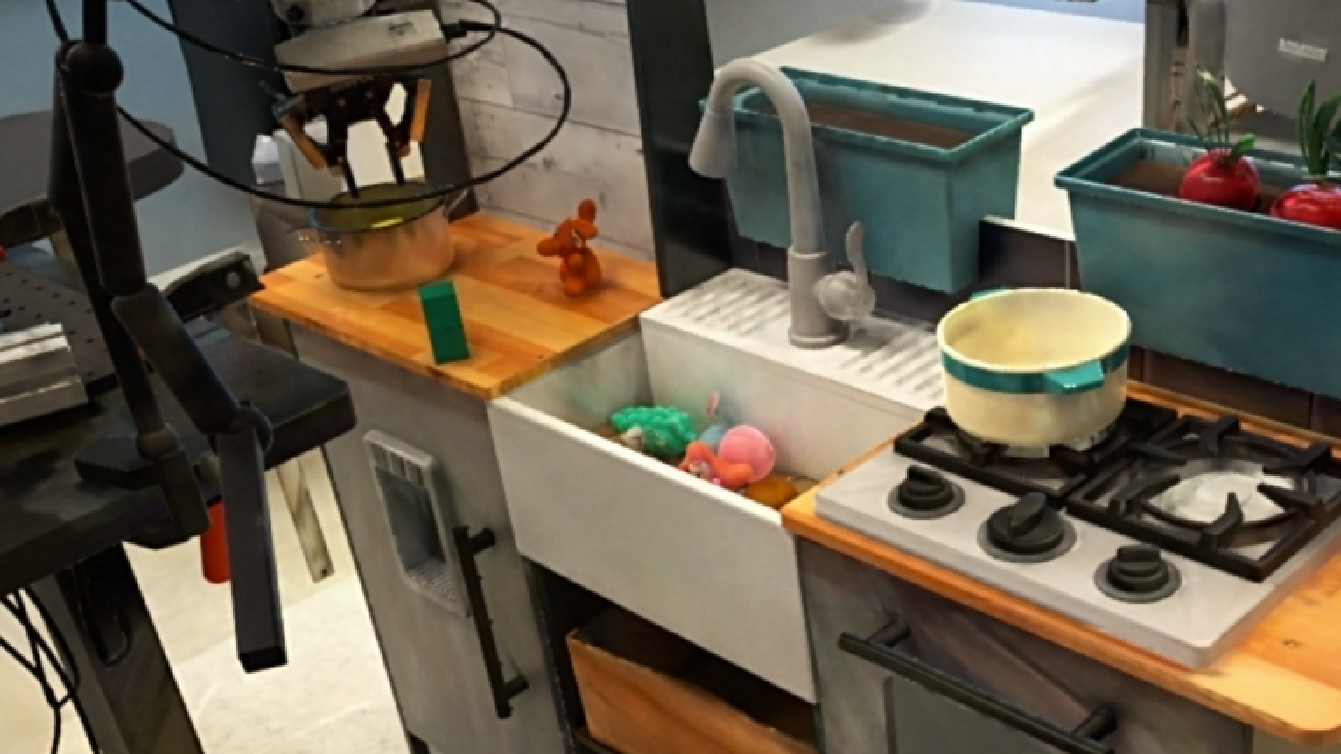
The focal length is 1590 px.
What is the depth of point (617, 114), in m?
1.388
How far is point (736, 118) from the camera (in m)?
1.257
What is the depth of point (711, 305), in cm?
135.4
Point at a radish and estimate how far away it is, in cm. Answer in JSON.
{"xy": [1207, 181], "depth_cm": 101.3}
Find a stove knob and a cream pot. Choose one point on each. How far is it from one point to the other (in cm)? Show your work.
Stove knob: at (1037, 523), depth ≈ 95.8 cm
Cream pot: at (1051, 387), depth ≈ 97.8 cm
Gap across the image ≈ 8.6 cm
Depth gap = 97.8 − 95.8 = 2.0 cm
Straight-line distance = √(gap across the image² + depth gap²) = √(8.6² + 2.0²) = 8.8 cm
